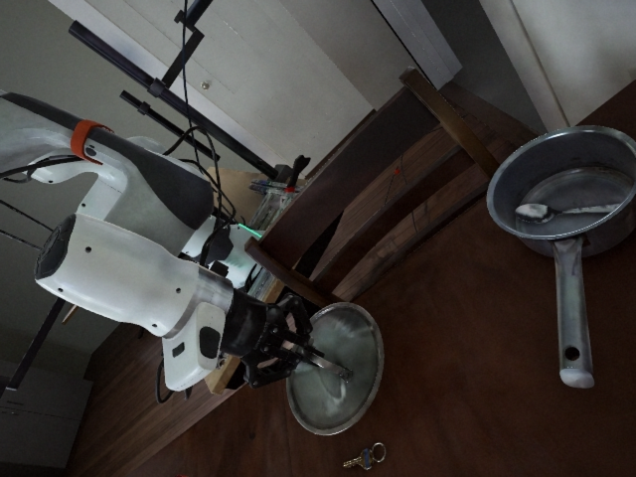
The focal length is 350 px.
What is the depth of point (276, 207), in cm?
105.0
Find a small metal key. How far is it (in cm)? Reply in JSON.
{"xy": [363, 457], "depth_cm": 49.0}
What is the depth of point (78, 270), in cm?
30.7
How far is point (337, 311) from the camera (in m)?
0.569
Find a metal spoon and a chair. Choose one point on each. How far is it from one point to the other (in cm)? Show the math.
Metal spoon: at (537, 215), depth ≈ 47.7 cm
Chair: at (341, 179), depth ≈ 61.8 cm
Gap in the image plane ≈ 26.9 cm
Depth gap = 61.8 - 47.7 = 14.1 cm
Distance = √(gap in the image plane² + depth gap²) = √(26.9² + 14.1²) = 30.4 cm
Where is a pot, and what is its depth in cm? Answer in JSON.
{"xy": [598, 154], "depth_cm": 42.7}
